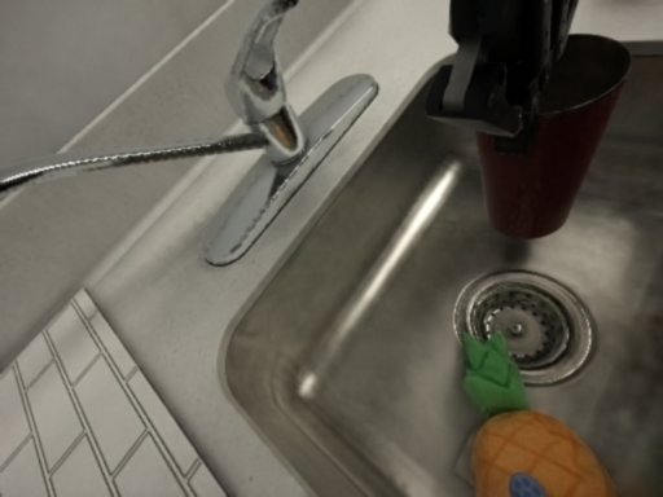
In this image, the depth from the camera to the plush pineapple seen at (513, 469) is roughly 19.3 cm.
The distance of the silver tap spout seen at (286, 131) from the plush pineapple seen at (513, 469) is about 29.2 cm.
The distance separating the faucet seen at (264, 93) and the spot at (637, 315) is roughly 36.1 cm.
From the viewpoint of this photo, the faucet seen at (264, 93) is 23.1 cm away.
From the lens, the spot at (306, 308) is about 32.8 cm away.
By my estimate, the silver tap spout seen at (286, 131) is 26.9 cm from the camera.
